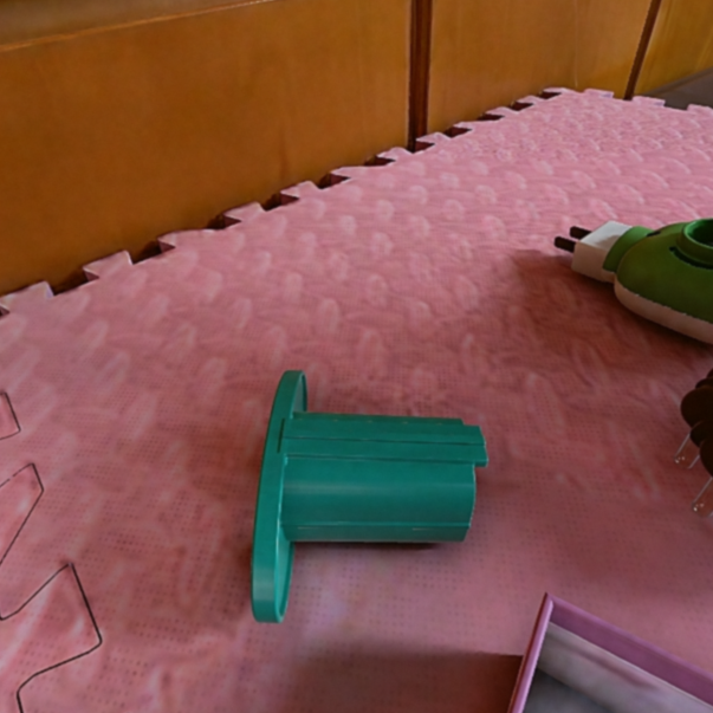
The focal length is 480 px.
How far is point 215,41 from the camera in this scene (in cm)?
26.0

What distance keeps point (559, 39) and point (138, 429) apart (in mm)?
530

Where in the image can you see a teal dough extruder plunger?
[369,485]

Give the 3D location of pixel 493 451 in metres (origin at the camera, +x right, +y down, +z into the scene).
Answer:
(0.046, 0.032, 0.172)

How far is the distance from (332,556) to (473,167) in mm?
304

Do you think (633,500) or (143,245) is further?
(143,245)

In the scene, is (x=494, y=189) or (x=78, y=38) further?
(x=494, y=189)

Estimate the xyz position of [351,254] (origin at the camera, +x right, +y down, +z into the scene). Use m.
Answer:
(-0.004, -0.058, 0.269)

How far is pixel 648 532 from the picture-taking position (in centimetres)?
15.1

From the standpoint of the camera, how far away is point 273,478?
122mm

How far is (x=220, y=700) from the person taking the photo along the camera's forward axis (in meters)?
0.119

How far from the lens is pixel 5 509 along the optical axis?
156mm

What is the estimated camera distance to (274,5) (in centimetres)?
27.2

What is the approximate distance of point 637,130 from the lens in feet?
1.310

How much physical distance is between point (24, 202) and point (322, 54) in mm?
207

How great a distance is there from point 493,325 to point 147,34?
0.231 metres

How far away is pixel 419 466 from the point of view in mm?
127

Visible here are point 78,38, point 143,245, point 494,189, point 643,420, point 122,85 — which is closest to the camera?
point 643,420
